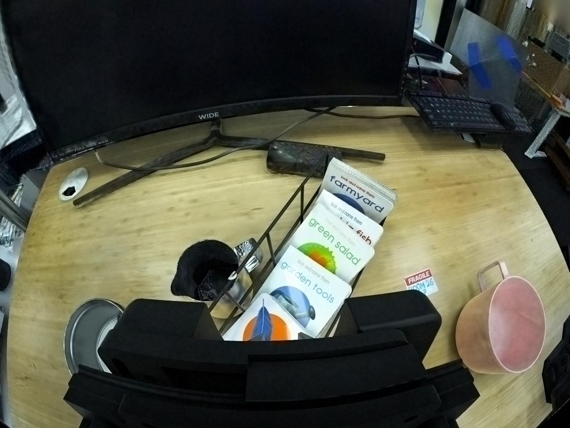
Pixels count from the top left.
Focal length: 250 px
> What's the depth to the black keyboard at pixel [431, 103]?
approx. 428 millimeters
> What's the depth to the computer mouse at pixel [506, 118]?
approx. 404 millimeters
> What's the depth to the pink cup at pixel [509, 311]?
approx. 248 millimeters
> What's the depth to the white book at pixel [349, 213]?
approx. 285 millimeters
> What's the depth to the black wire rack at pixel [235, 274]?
approx. 209 millimeters
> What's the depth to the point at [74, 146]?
approx. 352 millimeters
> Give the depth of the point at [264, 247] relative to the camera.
approx. 343 millimeters
